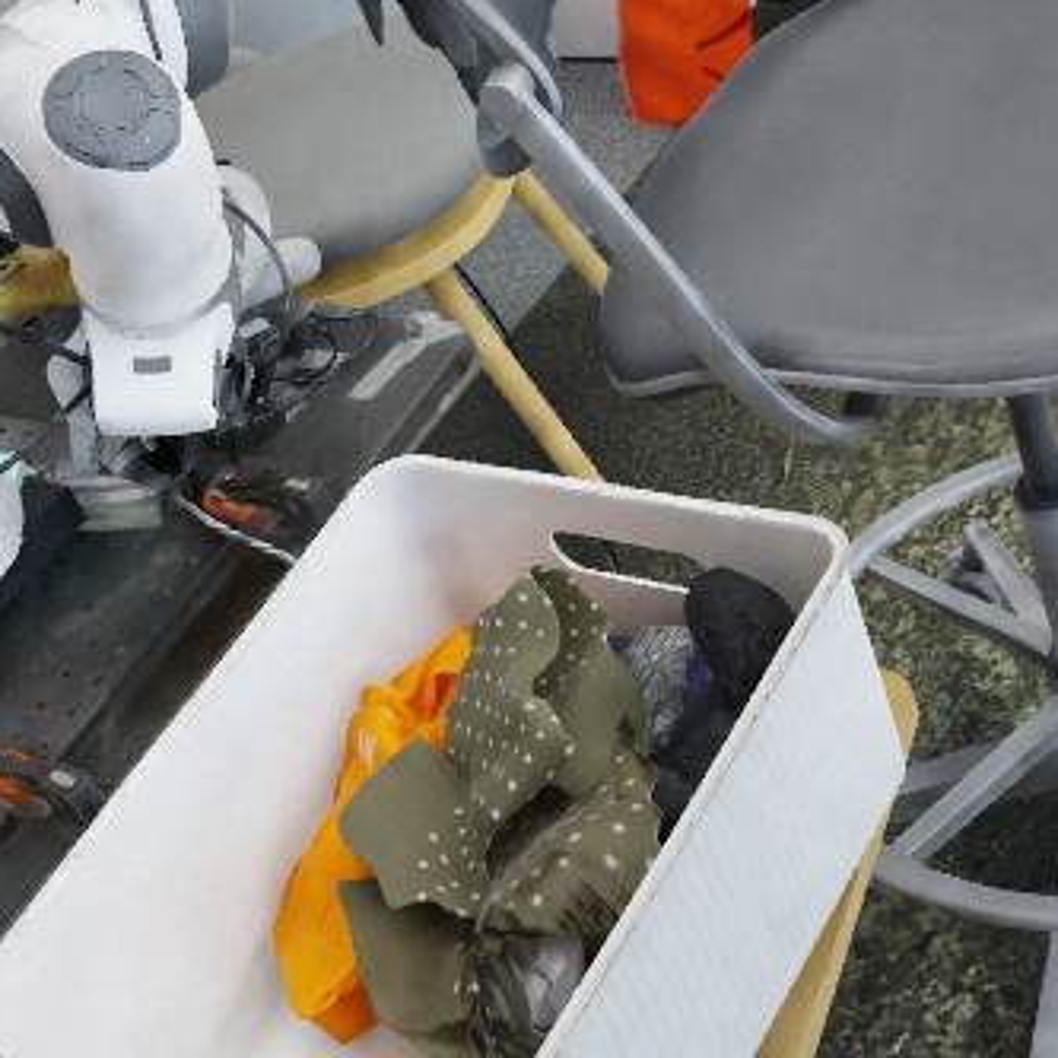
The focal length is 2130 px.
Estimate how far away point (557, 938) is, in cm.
95.9
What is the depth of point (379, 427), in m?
1.346
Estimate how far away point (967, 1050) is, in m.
1.709
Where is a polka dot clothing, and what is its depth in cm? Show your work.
Location: (532, 646)
Edge pixels: (370, 870), (606, 639)
Apparent size = √((606 - 370)² + (870 - 639)²) = 330 px
Physical size ≈ 16.1 cm
Distance = focal length · physical size / apparent size = 2130 · 16.1 / 330 = 103.9 cm
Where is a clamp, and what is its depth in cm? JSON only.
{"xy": [39, 776], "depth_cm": 114.7}
